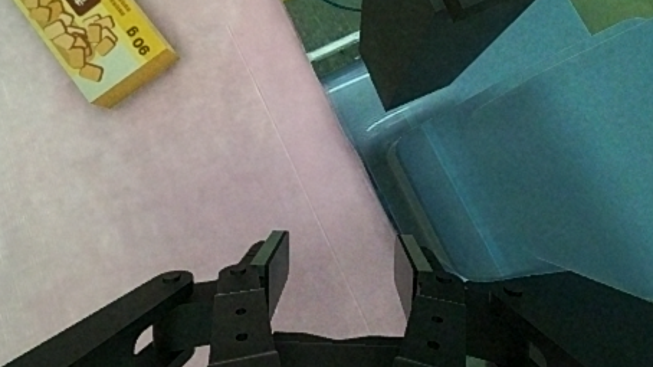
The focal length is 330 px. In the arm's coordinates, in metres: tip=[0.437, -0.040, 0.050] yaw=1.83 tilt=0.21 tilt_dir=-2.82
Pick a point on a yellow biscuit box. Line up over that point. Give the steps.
Yellow biscuit box: pixel (91, 30)
Spot straight below the gripper: (345, 224)
Gap right in the picture ≈ -0.206 m
Gap up in the picture ≈ 0.149 m
Picture right, in the arm's axes = (cos(yaw), sin(yaw)) = (cos(1.83), sin(1.83)) = (-0.256, 0.967)
Picture up, in the arm's axes = (-sin(yaw), cos(yaw)) = (-0.967, -0.256)
Move = gap right * picture right + gap up * picture up = -0.206 * (-0.256, 0.967) + 0.149 * (-0.967, -0.256) = (-0.091, -0.237) m
Goal = tip + move = (0.437, -0.040) + (-0.091, -0.237) = (0.346, -0.277) m
Length of the move = sqrt((-0.091)^2 + (-0.237)^2) = 0.254 m
Lined up before the move (within 0.02 m)? 0.254 >= 0.02, so no
